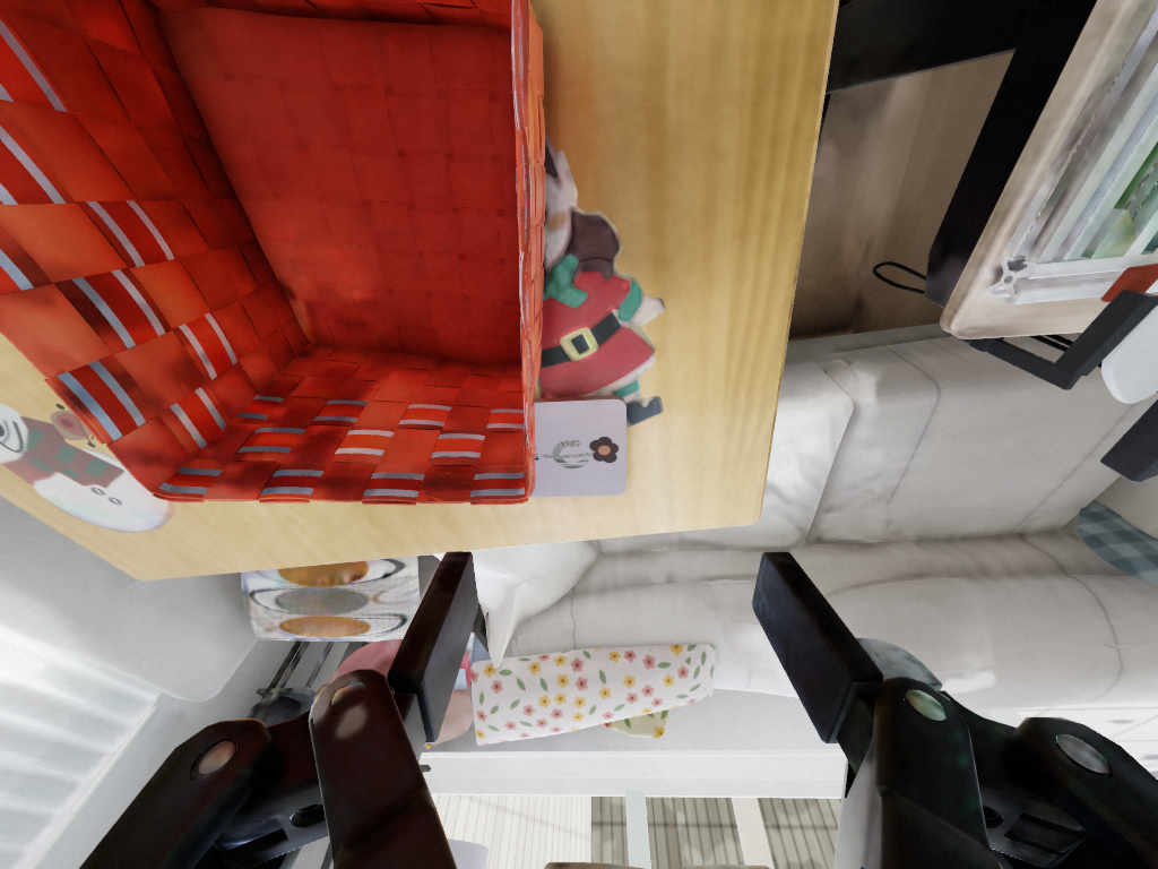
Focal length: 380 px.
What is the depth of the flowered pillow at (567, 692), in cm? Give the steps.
True size ≈ 69.8 cm
Endpoints: (472, 703), (714, 676)
Size in the image = √((714 - 472)² + (703 - 676)²) = 244 px
Distance = focal length · true size / size in the image = 380 · 69.8 / 244 = 108.7 cm
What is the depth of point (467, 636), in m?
0.102
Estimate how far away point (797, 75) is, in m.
0.119
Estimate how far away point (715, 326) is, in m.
0.170
